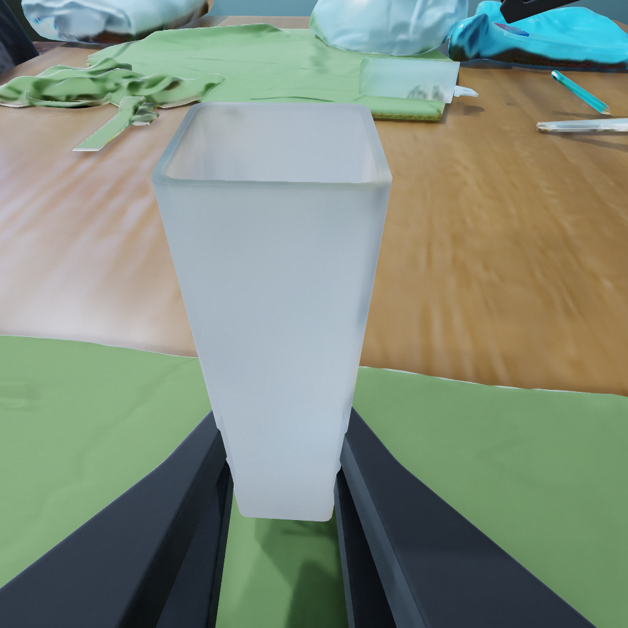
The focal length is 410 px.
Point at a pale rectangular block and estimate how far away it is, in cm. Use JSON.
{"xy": [389, 81], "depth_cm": 39.4}
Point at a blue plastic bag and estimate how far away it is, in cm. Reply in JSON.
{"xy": [563, 33], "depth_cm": 59.5}
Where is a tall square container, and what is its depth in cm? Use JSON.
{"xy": [241, 258], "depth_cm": 5.2}
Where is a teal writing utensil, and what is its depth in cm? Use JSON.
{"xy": [560, 76], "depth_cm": 45.4}
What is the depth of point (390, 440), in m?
0.143
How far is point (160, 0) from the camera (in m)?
0.596
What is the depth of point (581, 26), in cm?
59.2
